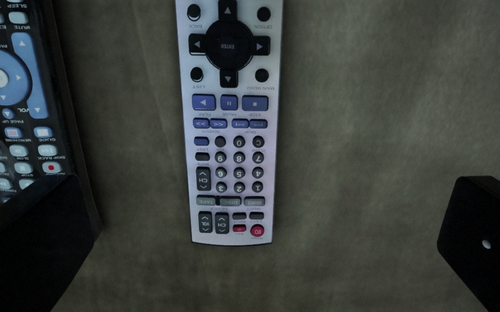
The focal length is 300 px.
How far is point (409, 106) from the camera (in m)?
0.17
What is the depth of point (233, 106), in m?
0.15
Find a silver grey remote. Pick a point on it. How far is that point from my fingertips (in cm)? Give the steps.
Where the fingertips would meet: at (263, 183), depth: about 8.3 cm
Silver grey remote: at (220, 41), depth: about 13.9 cm
Forward = object depth - fingertip depth = 13.9 - 8.3 = 5.6 cm
Right of the fingertips: about -1.7 cm
Down from the fingertips: about -6.1 cm
Straight-line distance = sqrt(forward^2 + right^2 + down^2) = sqrt(5.6^2 + (-1.7)^2 + (-6.1)^2) = 8.5 cm
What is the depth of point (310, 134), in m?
0.17
